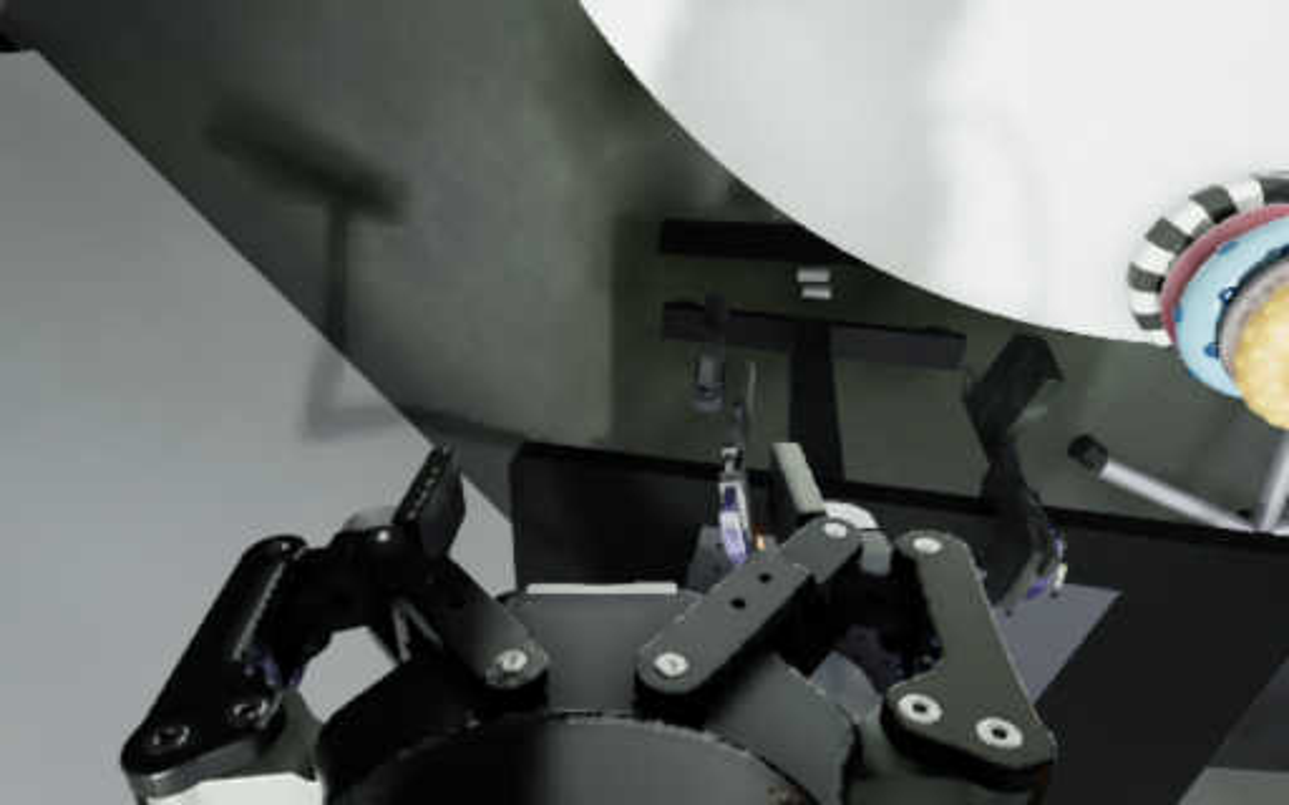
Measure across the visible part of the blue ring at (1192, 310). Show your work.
Actual size ≈ 7.5 cm
Opposite edges: (1199, 379), (1247, 231)
Size in the image = √((1247 − 1199)² + (379 − 231)²) = 156 px
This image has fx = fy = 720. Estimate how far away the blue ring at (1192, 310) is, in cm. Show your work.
Depth = focal length × actual size ÷ size in the image = 720 × 7.5 ÷ 156 = 34.6 cm
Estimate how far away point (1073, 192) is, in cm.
40.6
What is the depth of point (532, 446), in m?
0.576
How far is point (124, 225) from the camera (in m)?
1.494
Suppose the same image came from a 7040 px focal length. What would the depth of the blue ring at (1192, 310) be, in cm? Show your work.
Depth = focal length × actual size ÷ size in the image = 7040 × 7.5 ÷ 156 = 338.5 cm
